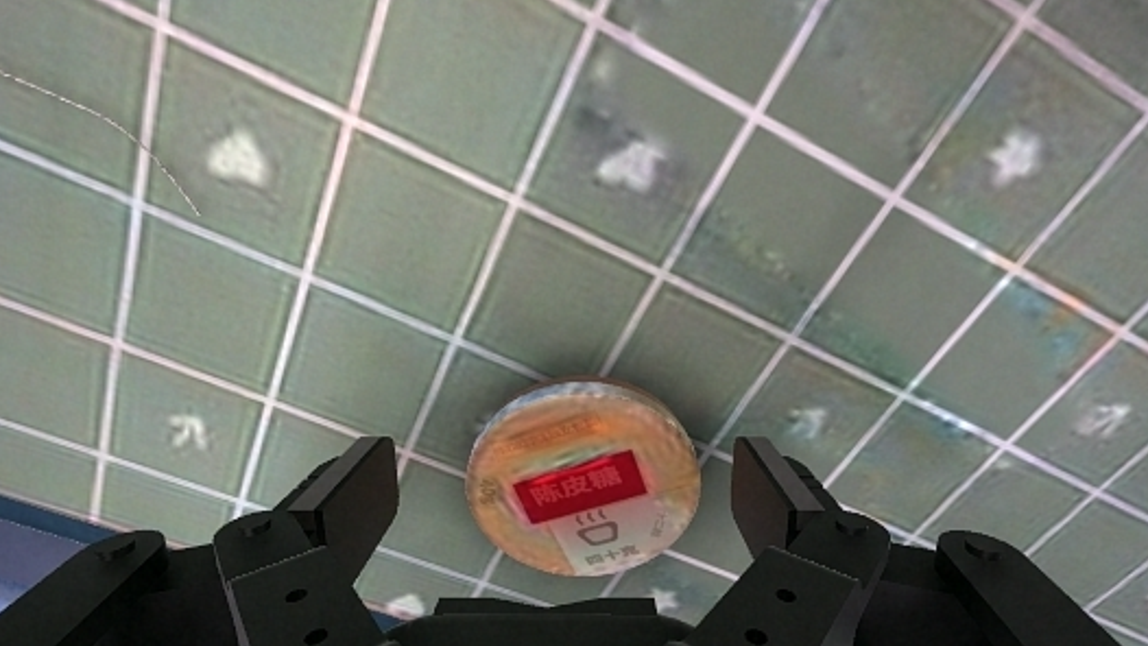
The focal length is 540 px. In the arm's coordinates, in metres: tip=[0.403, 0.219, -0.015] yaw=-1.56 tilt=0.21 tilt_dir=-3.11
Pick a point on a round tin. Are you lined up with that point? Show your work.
Round tin: at (634, 465)
Where the gripper would land: (568, 403)
Gap right in the image: about 0.021 m
Gap up in the image: about -0.025 m
Image right, in the arm's axes = (cos(yaw), sin(yaw)) = (cos(-1.56), sin(-1.56)) = (0.011, -1.000)
Image up, in the arm's axes = (-sin(yaw), cos(yaw)) = (1.000, 0.011)
Move = gap right * image right + gap up * image up = 0.021 * (0.011, -1.000) + (-0.025) * (1.000, 0.011) = (-0.025, -0.021) m
New position = tip + move = (0.403, 0.219) + (-0.025, -0.021) = (0.378, 0.198) m
Length of the move = sqrt((-0.025)^2 + (-0.021)^2) = 0.033 m
Lined up (within 0.02 m)? 0.033 >= 0.02, so no
